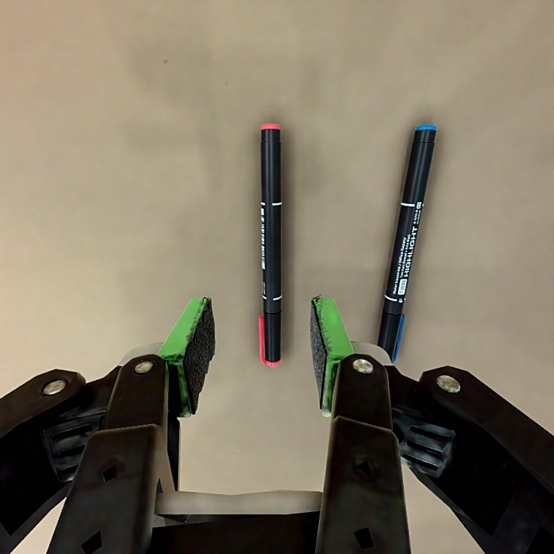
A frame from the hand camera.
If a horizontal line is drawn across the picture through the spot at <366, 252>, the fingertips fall below it.
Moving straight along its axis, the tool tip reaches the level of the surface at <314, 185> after 1.9in.
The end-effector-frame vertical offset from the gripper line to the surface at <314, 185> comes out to 1.9in up.
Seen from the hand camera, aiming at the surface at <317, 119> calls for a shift up.
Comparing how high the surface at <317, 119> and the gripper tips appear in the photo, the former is higher.
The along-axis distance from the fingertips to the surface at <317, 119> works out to 1.9in.
